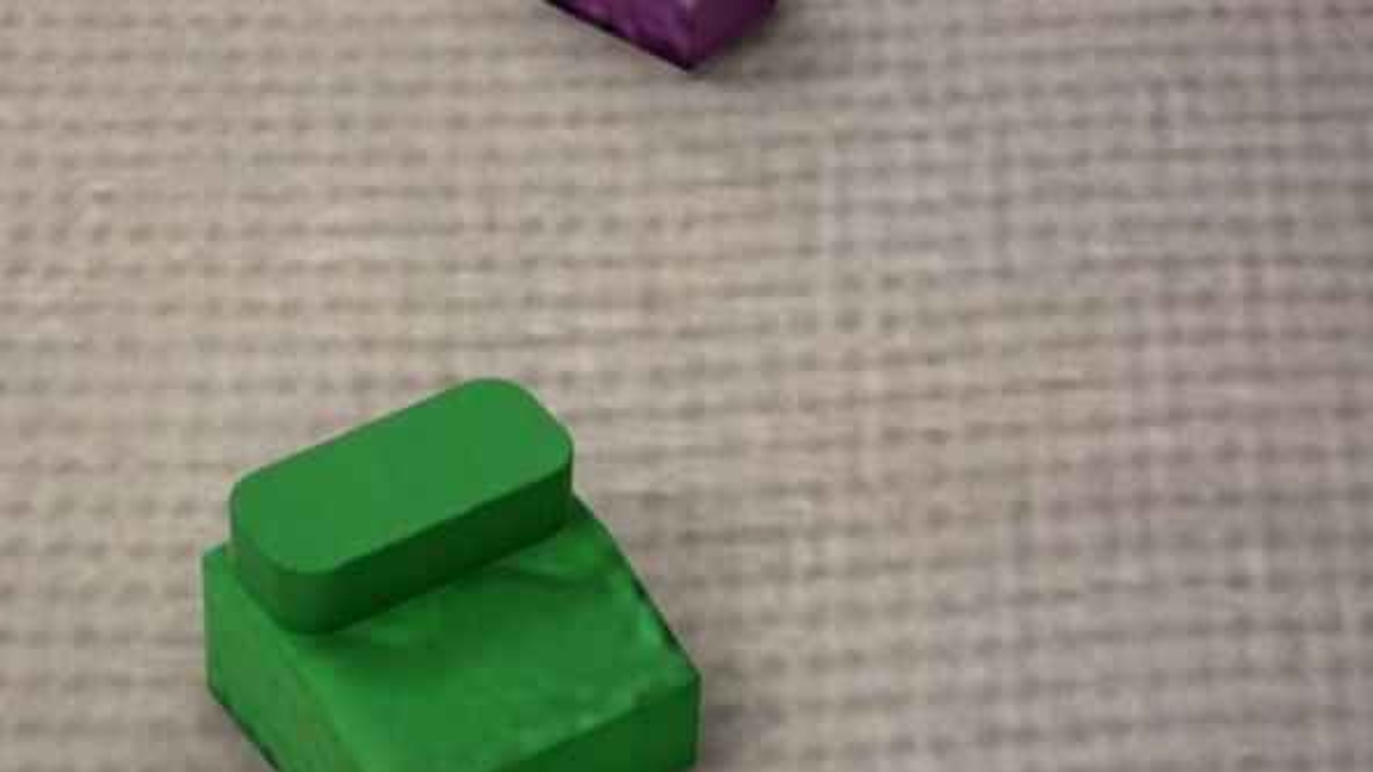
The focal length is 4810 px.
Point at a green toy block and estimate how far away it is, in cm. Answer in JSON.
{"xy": [455, 622], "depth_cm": 84.4}
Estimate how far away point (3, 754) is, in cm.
86.6
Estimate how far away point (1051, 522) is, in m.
0.912
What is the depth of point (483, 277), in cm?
96.3
